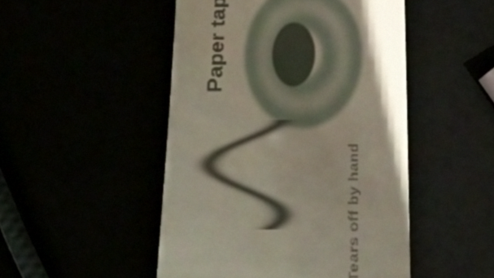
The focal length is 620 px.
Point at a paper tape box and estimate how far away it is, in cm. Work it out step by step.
Location: (277, 185)
Endpoints: (169, 112), (406, 112)
Apparent size = 406 − 169 = 237 px
Actual size ≈ 4.8 cm
Depth = focal length × actual size / apparent size = 620 × 4.8 / 237 = 12.6 cm
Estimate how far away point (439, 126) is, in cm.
14.2
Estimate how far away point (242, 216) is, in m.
0.123
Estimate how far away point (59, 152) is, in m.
0.142
